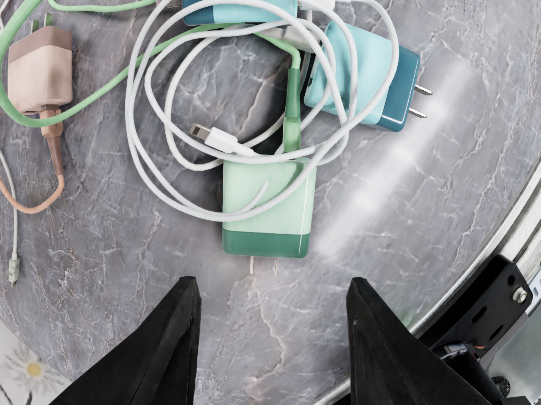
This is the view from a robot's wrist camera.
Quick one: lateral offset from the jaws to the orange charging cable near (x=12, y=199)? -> left: 16.1 cm
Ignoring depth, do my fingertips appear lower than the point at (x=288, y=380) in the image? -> no
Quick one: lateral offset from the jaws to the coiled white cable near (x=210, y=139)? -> left: 2.5 cm
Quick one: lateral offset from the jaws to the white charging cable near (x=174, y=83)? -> left: 4.4 cm
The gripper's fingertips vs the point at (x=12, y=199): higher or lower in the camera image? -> lower
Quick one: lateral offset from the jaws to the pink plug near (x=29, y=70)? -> left: 13.4 cm
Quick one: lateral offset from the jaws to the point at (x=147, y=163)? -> left: 5.8 cm
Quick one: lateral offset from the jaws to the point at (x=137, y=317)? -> left: 9.6 cm
